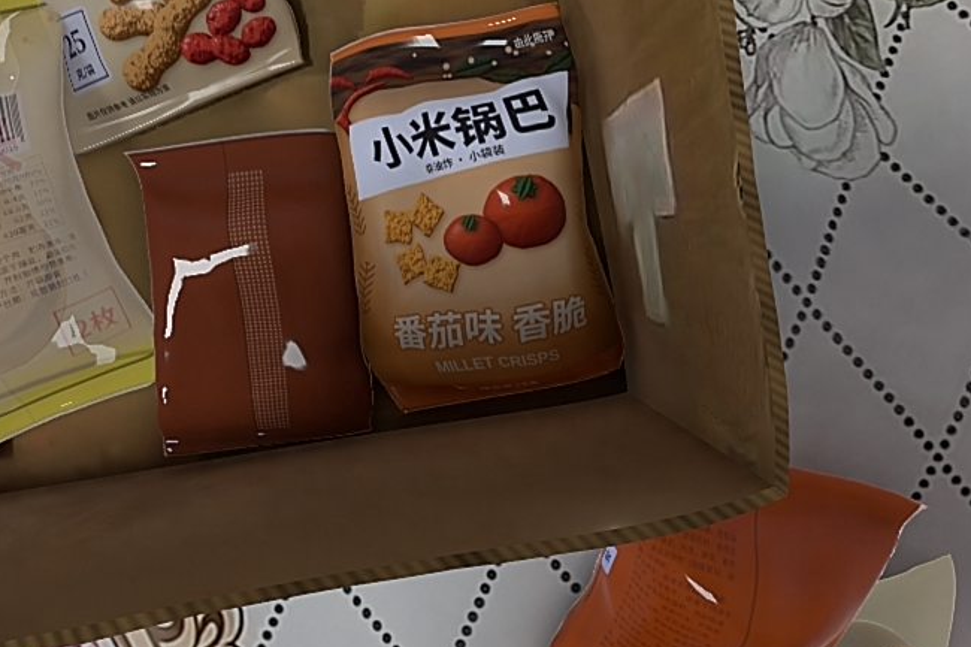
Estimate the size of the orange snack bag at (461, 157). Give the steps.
Actual size ≈ 11.3 cm
Edges: (438, 24), (502, 395)
Apparent size = sqrt((502 - 438)^2 + (395 - 24)^2) = 376 px
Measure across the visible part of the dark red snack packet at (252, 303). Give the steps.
Actual size ≈ 9.4 cm
Edges: (232, 136), (269, 443)
Apparent size = sqrt((269 - 232)^2 + (443 - 136)^2) = 309 px
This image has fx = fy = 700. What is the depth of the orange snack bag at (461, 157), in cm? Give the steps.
Distance from the camera = focal length * actual size / apparent size = 700 * 11.3 / 376 = 21.0 cm
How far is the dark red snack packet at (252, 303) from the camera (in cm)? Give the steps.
Distance from the camera = focal length * actual size / apparent size = 700 * 9.4 / 309 = 21.3 cm
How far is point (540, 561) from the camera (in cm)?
22.0
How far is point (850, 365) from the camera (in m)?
0.223
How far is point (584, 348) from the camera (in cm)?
20.3
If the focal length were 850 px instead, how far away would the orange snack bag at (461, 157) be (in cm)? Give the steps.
Distance from the camera = focal length * actual size / apparent size = 850 * 11.3 / 376 = 25.5 cm
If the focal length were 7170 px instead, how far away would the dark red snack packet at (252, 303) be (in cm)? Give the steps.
Distance from the camera = focal length * actual size / apparent size = 7170 * 9.4 / 309 = 218.1 cm
